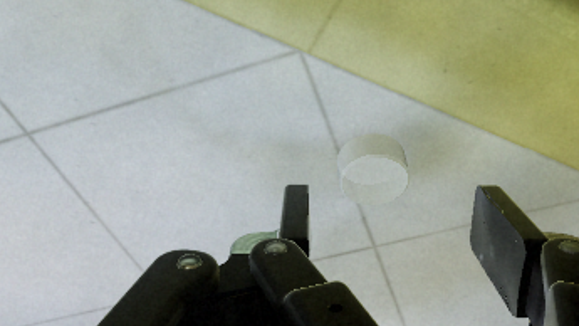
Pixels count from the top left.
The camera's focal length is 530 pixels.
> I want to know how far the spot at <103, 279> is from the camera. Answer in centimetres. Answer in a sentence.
The camera's distance to the spot at <103, 279> comes out to 26.0 cm.
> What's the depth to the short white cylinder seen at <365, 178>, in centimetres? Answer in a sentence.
The short white cylinder seen at <365, 178> is at a depth of 19.8 cm.
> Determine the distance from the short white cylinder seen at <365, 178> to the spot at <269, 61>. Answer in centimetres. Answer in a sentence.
The direct distance between the short white cylinder seen at <365, 178> and the spot at <269, 61> works out to 5.7 cm.
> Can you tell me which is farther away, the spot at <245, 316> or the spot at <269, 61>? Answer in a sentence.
Given the spot at <245, 316> and the spot at <269, 61>, the farther one from the lens is the spot at <269, 61>.
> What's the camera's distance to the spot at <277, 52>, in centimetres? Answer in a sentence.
By my estimate, the spot at <277, 52> is 17.7 cm from the camera.
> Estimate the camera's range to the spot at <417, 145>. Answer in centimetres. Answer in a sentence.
The estimated depth of the spot at <417, 145> from the camera is 20.4 cm.
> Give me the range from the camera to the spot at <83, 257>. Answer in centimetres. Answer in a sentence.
The camera is separated from the spot at <83, 257> by 24.9 cm.
